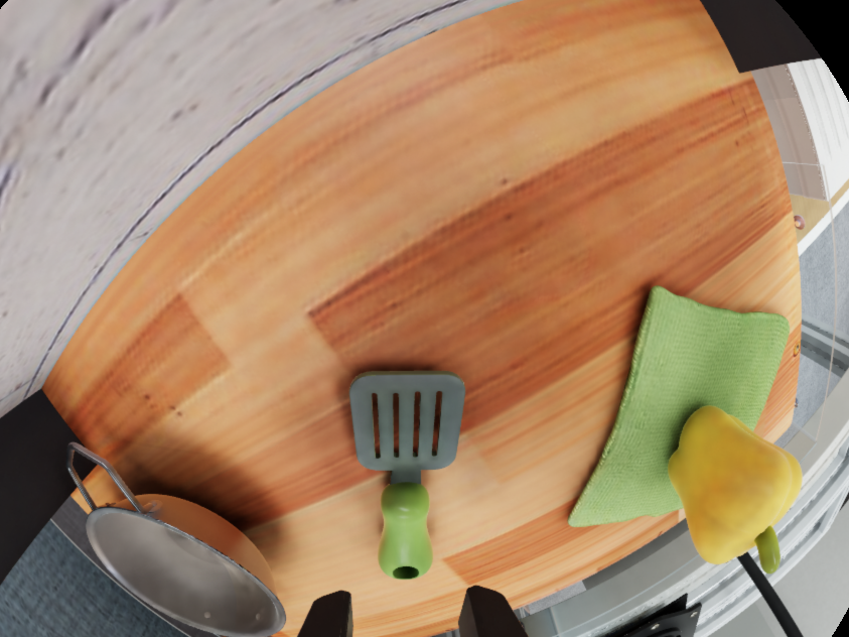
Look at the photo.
Lining my fingers up with the wok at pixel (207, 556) takes a sideways move of 10 cm to the left.
Considering the spot at pixel (127, 234) and the green cloth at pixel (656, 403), the one nearest the gripper tips turns out to be the green cloth.
The three-part move needed to put the fingertips on the spot at pixel (655, 168) is 8 cm to the right, 14 cm up and 3 cm forward.
Measured from the fingertips, the spot at pixel (422, 535) is 3 cm away.
